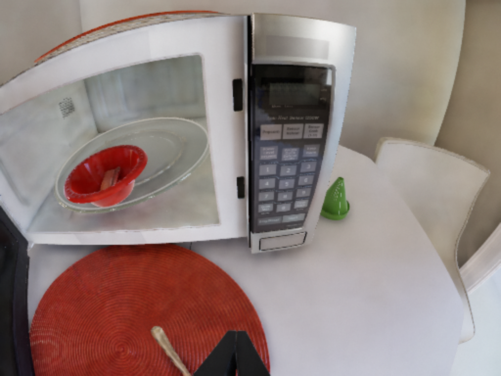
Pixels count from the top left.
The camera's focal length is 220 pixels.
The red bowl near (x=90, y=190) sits 35 cm from the gripper's fingertips.
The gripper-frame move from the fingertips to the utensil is 9 cm left, 13 cm down and 10 cm forward.
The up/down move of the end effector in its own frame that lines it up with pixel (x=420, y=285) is 11 cm down.
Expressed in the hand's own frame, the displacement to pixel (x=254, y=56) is 1 cm right, 16 cm up and 7 cm forward.
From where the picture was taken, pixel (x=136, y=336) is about 21 cm away.
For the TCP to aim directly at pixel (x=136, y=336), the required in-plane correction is 14 cm left and 13 cm down.
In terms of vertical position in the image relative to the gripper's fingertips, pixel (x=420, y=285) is further up.
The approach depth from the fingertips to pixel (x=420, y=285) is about 16 cm.
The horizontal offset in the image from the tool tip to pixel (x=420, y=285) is 28 cm right.
